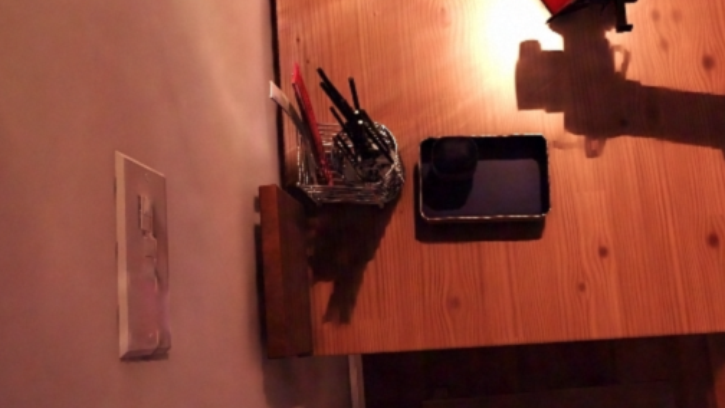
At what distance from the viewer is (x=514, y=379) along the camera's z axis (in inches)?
65.44

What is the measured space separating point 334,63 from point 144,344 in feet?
1.946

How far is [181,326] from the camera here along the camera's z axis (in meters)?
0.648

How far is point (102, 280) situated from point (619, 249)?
68.7 centimetres

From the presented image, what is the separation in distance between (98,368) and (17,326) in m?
0.094

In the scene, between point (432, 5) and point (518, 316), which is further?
point (432, 5)

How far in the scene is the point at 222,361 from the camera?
0.748 m

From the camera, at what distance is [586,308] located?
0.954m

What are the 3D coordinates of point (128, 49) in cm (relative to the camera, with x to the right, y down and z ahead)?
(-18.3, -12.2, 59.3)

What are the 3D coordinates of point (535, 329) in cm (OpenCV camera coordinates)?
(23.0, 16.7, 95.8)

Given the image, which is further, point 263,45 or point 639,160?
point 263,45

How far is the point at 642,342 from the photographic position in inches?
64.56

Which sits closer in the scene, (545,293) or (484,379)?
(545,293)

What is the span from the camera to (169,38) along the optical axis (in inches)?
27.00

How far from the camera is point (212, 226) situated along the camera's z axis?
75.7 centimetres

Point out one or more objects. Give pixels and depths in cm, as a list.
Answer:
- long white packet (285, 107): 83.1 cm
- wooden board (292, 313): 88.2 cm
- red packet (314, 131): 89.0 cm
- black chopsticks (357, 122): 79.2 cm

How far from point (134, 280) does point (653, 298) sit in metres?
0.683

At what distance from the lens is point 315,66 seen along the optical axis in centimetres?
105.3
